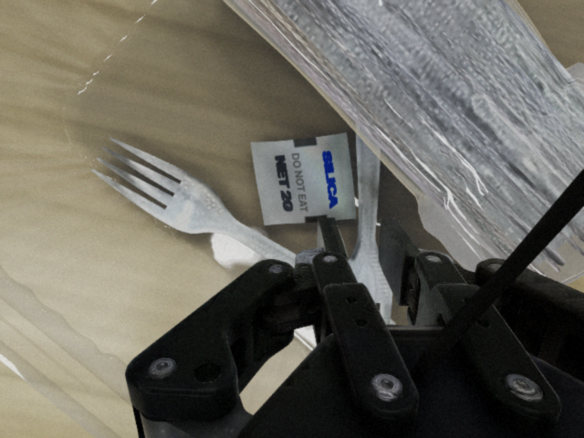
### depth check: the point at (x=262, y=317) beyond the point at (x=135, y=177)? Return a boolean.
false

### Please determine how far apart the fork @ (x=207, y=210) and the point at (x=303, y=282) are. Measure in inches. Digits only.
2.8

### Tell me the distance between the small white packet @ (x=324, y=174) and the point at (x=197, y=216). Measure in inches. Digits only.
2.4

